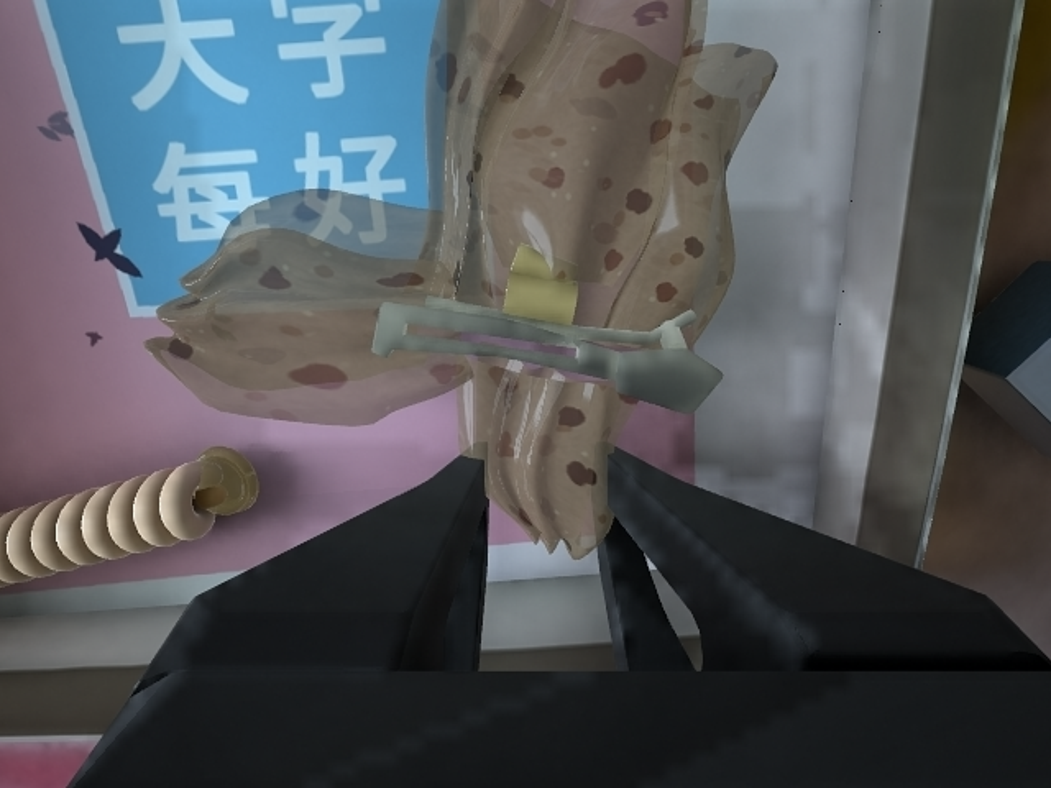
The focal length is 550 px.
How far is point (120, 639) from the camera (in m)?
0.140
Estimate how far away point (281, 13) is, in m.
0.109
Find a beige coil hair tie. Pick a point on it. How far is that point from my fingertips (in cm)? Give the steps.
Where the fingertips would meet: pixel (541, 468), depth ~ 12.0 cm
Beige coil hair tie: pixel (46, 527), depth ~ 12.3 cm
Forward = object depth - fingertip depth = 12.3 - 12.0 = 0.3 cm
Right of the fingertips ~ -11.0 cm
Down from the fingertips ~ 1.4 cm
Total distance = sqrt(forward**2 + right**2 + down**2) = sqrt(0.3**2 + (-11.0)**2 + 1.4**2) = 11.1 cm
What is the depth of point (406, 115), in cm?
11.5
